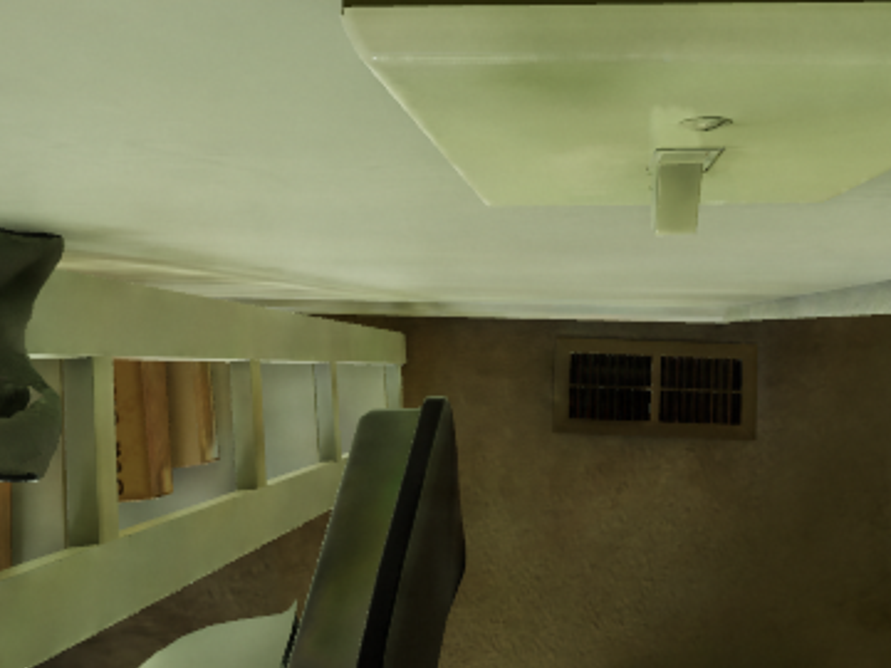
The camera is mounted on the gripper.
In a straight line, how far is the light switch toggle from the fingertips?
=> Distance from the claw tips to the light switch toggle is estimated at 0.061 m.
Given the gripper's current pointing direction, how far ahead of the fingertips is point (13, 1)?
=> In the gripper's forward direction, the gap from the tips to point (13, 1) measures 0.019 m.
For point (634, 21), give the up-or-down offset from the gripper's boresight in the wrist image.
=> The vertical component of point (634, 21)'s offset from the gripper axis, in the wrist image, is 0.041 m up.
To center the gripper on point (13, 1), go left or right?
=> Relative to the end effector, point (13, 1) falls on the left.
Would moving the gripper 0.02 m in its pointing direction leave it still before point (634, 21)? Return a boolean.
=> false
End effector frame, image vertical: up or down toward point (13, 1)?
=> Judging by the wrist camera, the tool tip reaches alignment with point (13, 1) by moving up.
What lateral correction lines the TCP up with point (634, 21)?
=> The lateral shift required before the jaws line up with point (634, 21) is 0.008 m left.
